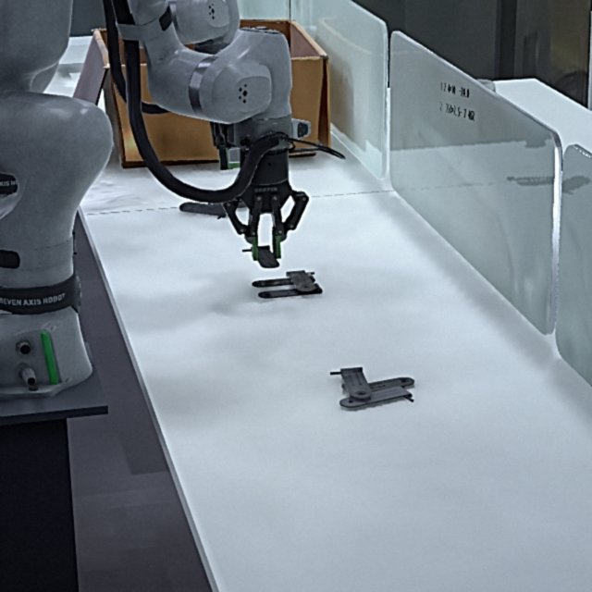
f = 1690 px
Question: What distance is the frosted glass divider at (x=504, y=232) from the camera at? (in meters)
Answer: Approx. 2.53 m

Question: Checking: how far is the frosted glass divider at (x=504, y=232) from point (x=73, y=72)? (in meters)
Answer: Approx. 2.05 m

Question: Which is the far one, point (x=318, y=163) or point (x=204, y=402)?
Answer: Point (x=318, y=163)

